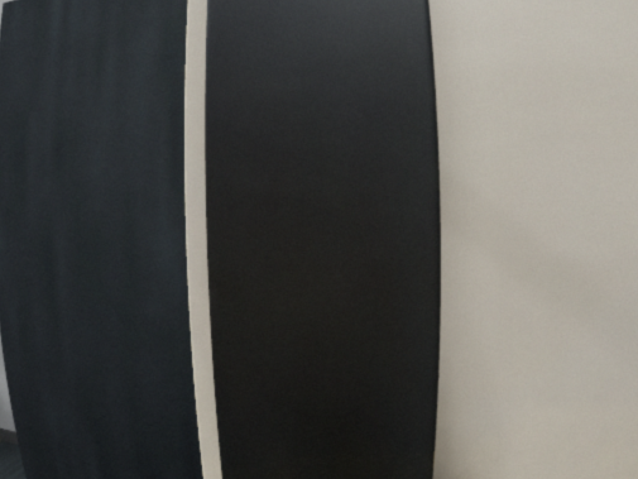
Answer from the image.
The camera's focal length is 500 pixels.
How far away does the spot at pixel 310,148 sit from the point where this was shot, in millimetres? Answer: 61 mm.
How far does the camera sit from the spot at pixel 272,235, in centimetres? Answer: 6.3 cm.
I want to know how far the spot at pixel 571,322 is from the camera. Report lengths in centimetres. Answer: 9.0 cm.
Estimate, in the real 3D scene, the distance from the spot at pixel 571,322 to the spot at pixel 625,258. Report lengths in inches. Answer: 0.7 in.
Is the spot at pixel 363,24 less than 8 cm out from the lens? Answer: Yes.
